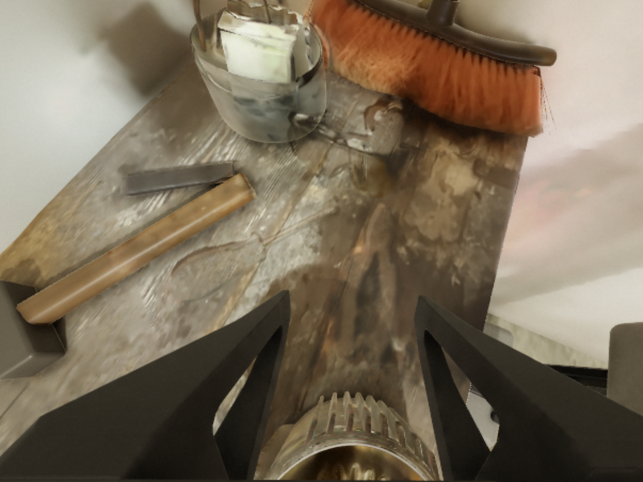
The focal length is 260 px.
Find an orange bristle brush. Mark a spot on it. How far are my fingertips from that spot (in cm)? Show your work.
Where the fingertips would meet: at (353, 306), depth ~ 11.6 cm
Orange bristle brush: at (389, 30), depth ~ 35.2 cm
Forward = object depth - fingertip depth = 35.2 - 11.6 = 23.6 cm
Right of the fingertips ~ 4.4 cm
Down from the fingertips ~ -31.4 cm
Straight-line distance = sqrt(forward**2 + right**2 + down**2) = sqrt(23.6**2 + 4.4**2 + (-31.4)**2) = 39.5 cm
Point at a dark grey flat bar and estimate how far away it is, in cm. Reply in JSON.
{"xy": [131, 189], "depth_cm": 33.0}
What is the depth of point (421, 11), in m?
0.347
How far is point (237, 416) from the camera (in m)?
0.083
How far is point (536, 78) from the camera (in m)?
0.337
